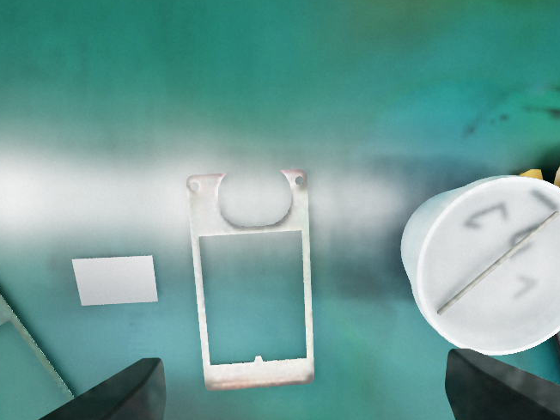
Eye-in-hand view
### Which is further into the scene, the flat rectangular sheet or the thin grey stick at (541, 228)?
the flat rectangular sheet

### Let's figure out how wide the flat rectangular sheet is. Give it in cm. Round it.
2 cm

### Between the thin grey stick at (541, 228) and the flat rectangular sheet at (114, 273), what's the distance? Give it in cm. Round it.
17 cm

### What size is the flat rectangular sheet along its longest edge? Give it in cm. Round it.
3 cm

